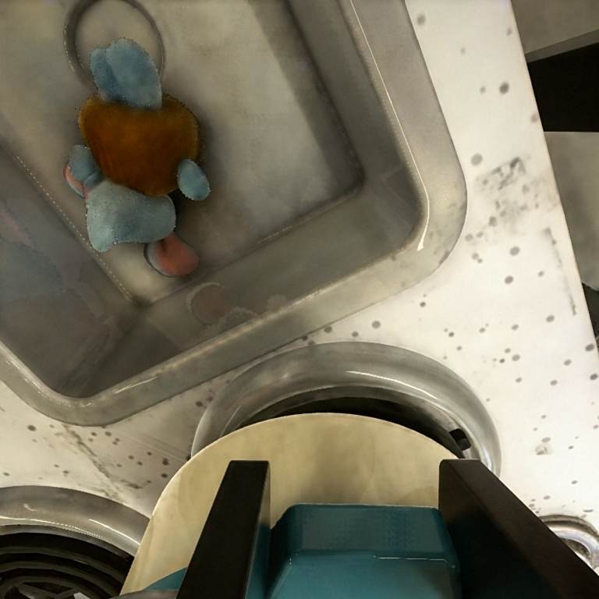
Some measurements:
[request] Find the distance between the point at (176, 126) and the camera. (Unit: centimetres)
[reply] 14.6 cm.
[request] What distance is the point at (147, 533) from the camera at, in centimetres?
[reply] 10.2 cm.
[request] Estimate the camera's range to the point at (423, 168). (Unit: centimetres)
[reply] 11.1 cm.
[request] Next: the point at (426, 101) or the point at (266, 11), which is closer to the camera?
[reply] The point at (426, 101).
[request] Tell me how far it is between the point at (147, 533) and the point at (116, 135). (Unit: centimetres)
[reply] 13.4 cm.
[request] Tell me the distance from the viewpoint to the point at (116, 135). (Unit: centimetres)
[reply] 13.8 cm.
[request] Tell me how far into the scene the point at (83, 9) sits, measured from the camera. (Unit: centimetres)
[reply] 15.3 cm.
